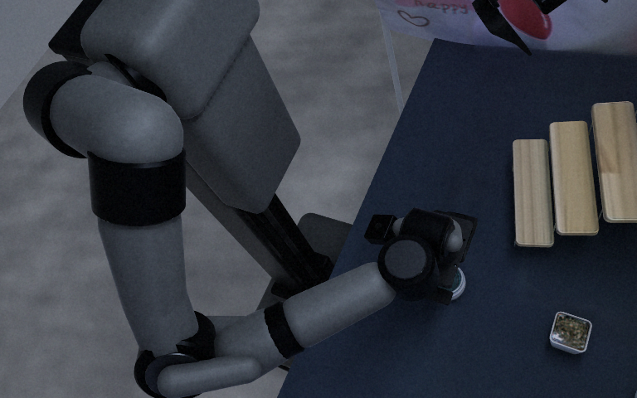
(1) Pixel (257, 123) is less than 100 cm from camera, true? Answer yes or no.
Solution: yes
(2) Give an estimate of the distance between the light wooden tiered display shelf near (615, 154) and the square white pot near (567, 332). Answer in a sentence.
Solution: They're about 26.8 cm apart.
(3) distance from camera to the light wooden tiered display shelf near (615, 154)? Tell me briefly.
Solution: Close to 74.8 cm.
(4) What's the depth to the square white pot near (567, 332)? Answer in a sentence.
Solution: The square white pot near (567, 332) sits about 75.8 cm away.
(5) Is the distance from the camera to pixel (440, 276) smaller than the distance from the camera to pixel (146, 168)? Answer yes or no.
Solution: no
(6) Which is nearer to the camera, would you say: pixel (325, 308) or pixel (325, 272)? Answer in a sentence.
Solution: That's pixel (325, 308).
